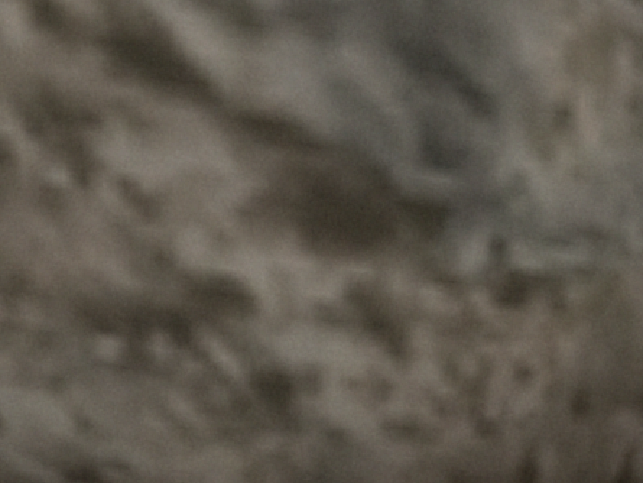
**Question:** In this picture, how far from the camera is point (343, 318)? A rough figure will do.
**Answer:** 9 centimetres

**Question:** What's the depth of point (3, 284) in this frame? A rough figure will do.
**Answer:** 8 centimetres

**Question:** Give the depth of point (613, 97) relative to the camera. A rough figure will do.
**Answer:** 8 centimetres

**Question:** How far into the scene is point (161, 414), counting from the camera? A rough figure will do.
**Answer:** 9 centimetres

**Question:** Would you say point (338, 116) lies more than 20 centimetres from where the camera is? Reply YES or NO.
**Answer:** NO

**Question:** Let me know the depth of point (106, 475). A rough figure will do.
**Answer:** 9 centimetres

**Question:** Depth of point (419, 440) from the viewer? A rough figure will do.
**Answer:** 10 centimetres

